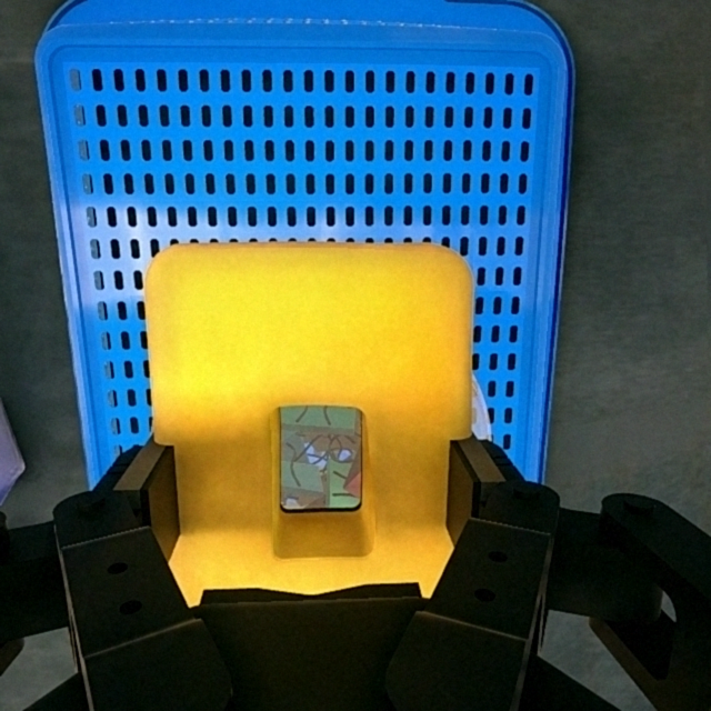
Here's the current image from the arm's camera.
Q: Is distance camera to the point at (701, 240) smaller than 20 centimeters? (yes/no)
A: No
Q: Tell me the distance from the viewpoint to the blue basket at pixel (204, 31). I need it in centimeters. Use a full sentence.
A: In camera coordinates, the blue basket at pixel (204, 31) has a depth of 21.5 centimeters.
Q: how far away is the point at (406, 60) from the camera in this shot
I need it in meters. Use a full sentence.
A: The depth of the point at (406, 60) is 0.219 meters.
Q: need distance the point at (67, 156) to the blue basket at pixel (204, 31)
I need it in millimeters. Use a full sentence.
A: The actual distance between the point at (67, 156) and the blue basket at pixel (204, 31) is close to 67 millimeters.
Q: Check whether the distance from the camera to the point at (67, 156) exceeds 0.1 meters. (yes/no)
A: Yes
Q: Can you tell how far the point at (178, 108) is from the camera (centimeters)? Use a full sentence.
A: The camera sees the point at (178, 108) at a depth of 21.9 centimeters.
